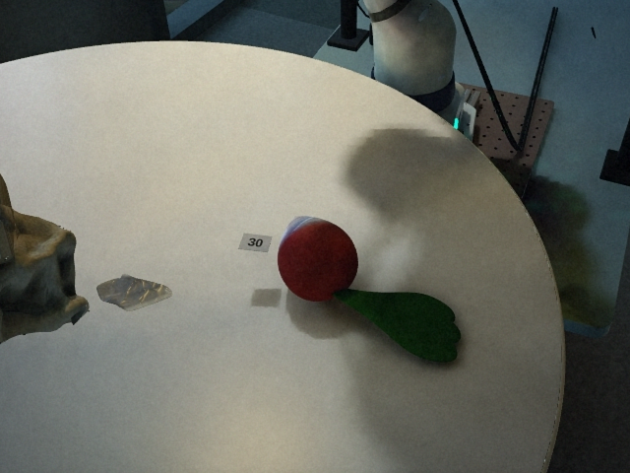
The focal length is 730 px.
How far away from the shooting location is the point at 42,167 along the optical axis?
0.86 meters

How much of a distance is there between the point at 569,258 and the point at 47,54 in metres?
0.78

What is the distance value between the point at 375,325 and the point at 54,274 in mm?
324

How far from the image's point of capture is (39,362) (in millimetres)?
660

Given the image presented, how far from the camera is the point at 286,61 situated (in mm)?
1008

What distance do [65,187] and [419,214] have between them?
396 mm

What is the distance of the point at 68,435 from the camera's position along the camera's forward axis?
607 millimetres

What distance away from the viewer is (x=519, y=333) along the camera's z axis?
0.66 metres

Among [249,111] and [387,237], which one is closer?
[387,237]

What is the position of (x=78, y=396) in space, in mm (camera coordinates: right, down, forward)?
(-202, 137, 633)

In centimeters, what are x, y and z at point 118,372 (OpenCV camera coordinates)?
(-17.2, 12.0, 64.9)

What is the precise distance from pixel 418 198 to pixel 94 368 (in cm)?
37.5

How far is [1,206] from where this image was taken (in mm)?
411

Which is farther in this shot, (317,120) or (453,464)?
(317,120)

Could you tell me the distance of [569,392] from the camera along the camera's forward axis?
1.89m

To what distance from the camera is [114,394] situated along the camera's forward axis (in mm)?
633

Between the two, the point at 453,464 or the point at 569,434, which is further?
the point at 569,434
